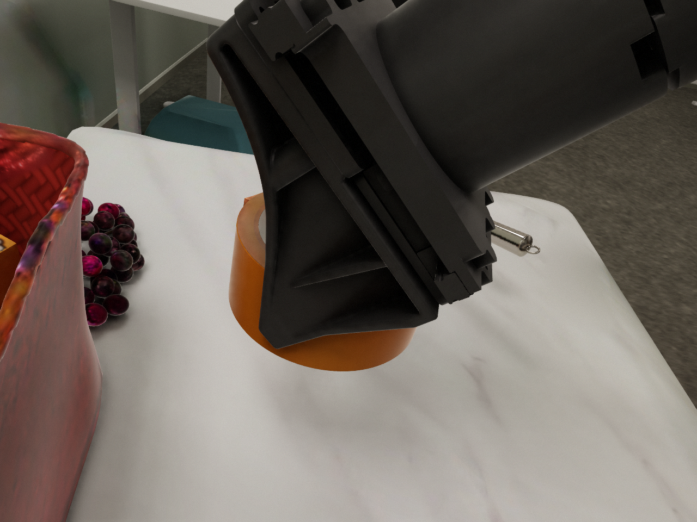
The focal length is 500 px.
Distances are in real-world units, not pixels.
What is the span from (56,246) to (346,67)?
5.96 inches

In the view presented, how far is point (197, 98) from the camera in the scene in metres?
1.892

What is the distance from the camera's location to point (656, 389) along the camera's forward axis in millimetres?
428

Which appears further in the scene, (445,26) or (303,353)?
(303,353)

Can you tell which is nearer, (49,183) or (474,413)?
(49,183)

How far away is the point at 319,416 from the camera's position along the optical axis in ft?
1.125

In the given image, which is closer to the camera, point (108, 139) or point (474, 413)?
point (474, 413)

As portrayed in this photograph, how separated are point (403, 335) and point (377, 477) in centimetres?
14.1

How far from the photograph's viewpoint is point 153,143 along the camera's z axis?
24.68 inches

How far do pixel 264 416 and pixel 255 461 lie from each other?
0.110 ft

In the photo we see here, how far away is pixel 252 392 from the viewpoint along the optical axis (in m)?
0.349

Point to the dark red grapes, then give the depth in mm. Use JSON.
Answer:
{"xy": [125, 240], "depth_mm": 421}

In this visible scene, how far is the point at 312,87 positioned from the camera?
5.09 inches

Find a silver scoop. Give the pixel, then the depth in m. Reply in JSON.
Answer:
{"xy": [517, 242], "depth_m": 0.424}

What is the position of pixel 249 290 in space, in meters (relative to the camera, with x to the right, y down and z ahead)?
(-0.041, 0.012, 0.207)

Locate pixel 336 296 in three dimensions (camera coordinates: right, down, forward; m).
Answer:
(-0.004, 0.013, 0.179)

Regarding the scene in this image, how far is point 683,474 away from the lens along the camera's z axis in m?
0.358

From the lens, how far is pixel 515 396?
0.391 meters
